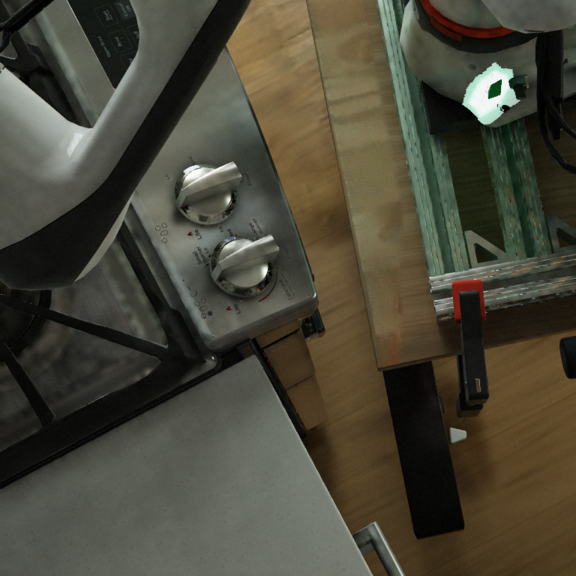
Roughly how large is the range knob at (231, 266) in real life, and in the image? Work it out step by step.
Physical span ≈ 5.3 cm
Edges: (209, 267), (272, 265)
Span in pixels = √((272 - 209)² + (267 - 265)²) = 63 px
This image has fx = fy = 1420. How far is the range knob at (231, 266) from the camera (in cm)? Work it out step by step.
Depth = focal length × physical span / span in pixels = 1420 × 5.3 / 63 = 119.5 cm
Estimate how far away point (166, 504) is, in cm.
114.6
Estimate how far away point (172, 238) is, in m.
1.16
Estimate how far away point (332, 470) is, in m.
2.04
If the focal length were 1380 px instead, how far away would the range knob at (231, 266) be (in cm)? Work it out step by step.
Depth = focal length × physical span / span in pixels = 1380 × 5.3 / 63 = 116.1 cm
